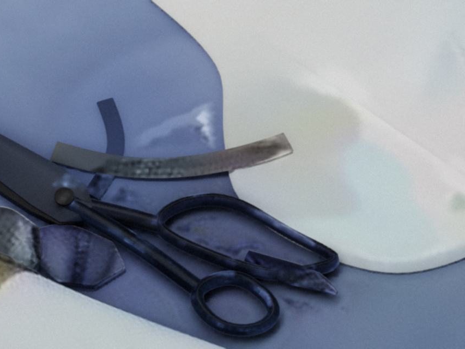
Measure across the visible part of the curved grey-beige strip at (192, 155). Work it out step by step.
Actual span ≈ 11.8 cm
Endpoints: (55, 161), (288, 152)
Span in pixels = √((288 - 55)² + (161 - 152)²) = 233 px
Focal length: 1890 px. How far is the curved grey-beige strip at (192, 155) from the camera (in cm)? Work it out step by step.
Distance from the camera = focal length × actual span / span in pixels = 1890 × 11.8 / 233 = 95.7 cm
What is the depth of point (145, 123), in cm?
97.1
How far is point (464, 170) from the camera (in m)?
0.958
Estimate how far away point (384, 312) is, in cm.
92.2
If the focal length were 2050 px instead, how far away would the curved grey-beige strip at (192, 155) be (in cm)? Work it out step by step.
Distance from the camera = focal length × actual span / span in pixels = 2050 × 11.8 / 233 = 103.8 cm
